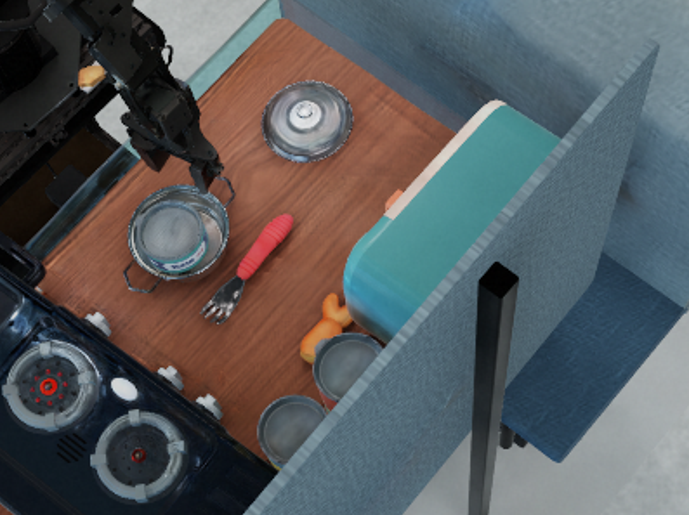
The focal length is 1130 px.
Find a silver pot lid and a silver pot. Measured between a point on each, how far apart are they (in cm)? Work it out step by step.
Silver pot lid: pixel (301, 127), depth ≈ 114.9 cm
Silver pot: pixel (203, 205), depth ≈ 114.2 cm
Difference across the image ≈ 12.6 cm
Depth difference = 114.9 - 114.2 = 0.7 cm
Distance = √(difference across the image² + depth difference²) = √(12.6² + 0.7²) = 12.6 cm
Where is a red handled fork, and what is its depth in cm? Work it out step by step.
Pixel: (229, 293)
Edges: (218, 308), (290, 215)
Apparent span = √((290 - 218)² + (308 - 215)²) = 118 px
True span ≈ 11.8 cm
Depth = focal length × true span / apparent span = 1130 × 11.8 / 118 = 113.0 cm
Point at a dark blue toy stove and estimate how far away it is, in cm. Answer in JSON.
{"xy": [169, 462], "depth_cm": 102.8}
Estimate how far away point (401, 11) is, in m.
1.216
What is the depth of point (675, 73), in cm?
105.1
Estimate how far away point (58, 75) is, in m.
1.181
